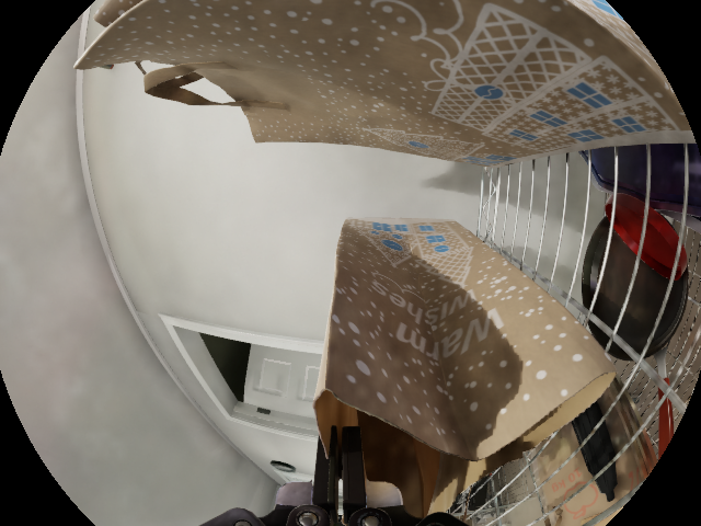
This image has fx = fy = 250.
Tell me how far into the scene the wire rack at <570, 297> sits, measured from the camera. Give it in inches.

about 5.9 in

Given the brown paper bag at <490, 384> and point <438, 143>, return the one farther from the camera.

point <438, 143>

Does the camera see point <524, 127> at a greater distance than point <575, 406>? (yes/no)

yes

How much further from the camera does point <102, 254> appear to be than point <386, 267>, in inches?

about 22.7 in

